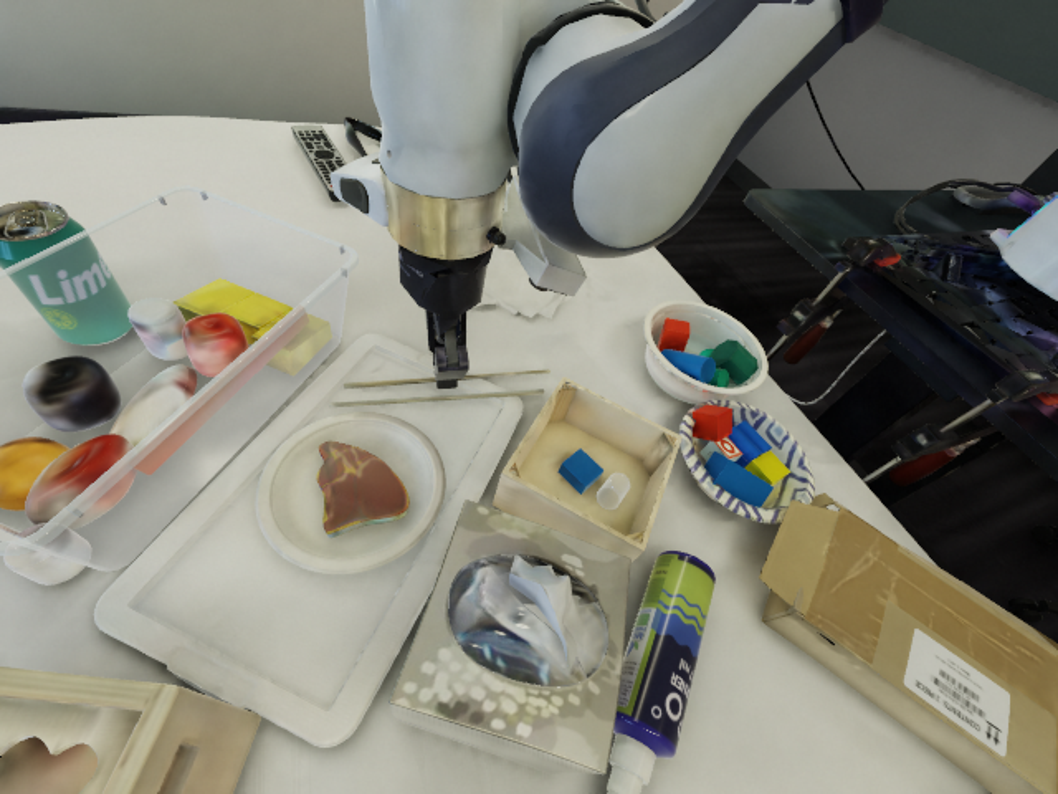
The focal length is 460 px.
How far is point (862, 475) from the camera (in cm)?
146.4
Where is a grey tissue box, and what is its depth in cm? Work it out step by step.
Position in the image: (505, 680)
Edges: (426, 607), (621, 675)
Apparent span = √((621 − 426)² + (675 − 607)²) = 207 px
Real span ≈ 10.9 cm
Depth = focal length × real span ÷ apparent span = 460 × 10.9 ÷ 207 = 24.2 cm
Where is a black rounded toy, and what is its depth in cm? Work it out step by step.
Position in the image: (91, 387)
Edges: (54, 359), (89, 429)
Apparent span = √((89 − 54)² + (429 − 359)²) = 78 px
Real span ≈ 6.2 cm
Depth = focal length × real span ÷ apparent span = 460 × 6.2 ÷ 78 = 36.6 cm
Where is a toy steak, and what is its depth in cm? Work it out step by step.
Position in the image: (361, 500)
Edges: (322, 490), (399, 479)
Apparent span = √((399 − 322)² + (490 − 479)²) = 78 px
Real span ≈ 6.3 cm
Depth = focal length × real span ÷ apparent span = 460 × 6.3 ÷ 78 = 37.2 cm
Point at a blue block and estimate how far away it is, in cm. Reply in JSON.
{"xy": [706, 369], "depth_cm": 50.5}
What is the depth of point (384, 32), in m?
0.233
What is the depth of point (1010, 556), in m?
1.482
